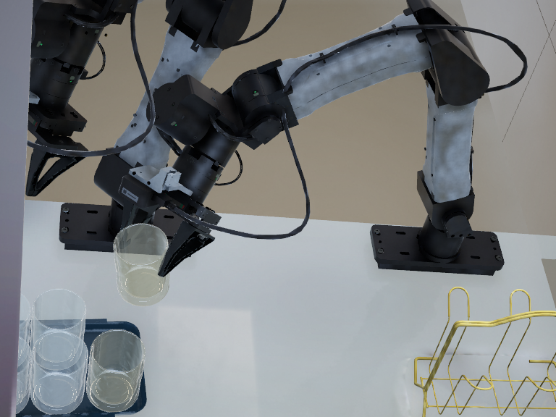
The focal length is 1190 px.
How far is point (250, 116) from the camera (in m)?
1.431
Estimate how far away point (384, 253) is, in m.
1.751
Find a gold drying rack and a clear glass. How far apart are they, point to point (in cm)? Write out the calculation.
Gold drying rack: at (425, 405), depth ≈ 158.0 cm
Clear glass: at (138, 289), depth ≈ 148.1 cm
Offset in the image plane ≈ 40.3 cm
Depth offset = 158.0 − 148.1 = 9.9 cm
Total distance = √(offset in the image plane² + depth offset²) = √(40.3² + 9.9²) = 41.5 cm
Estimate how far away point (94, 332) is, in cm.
158.7
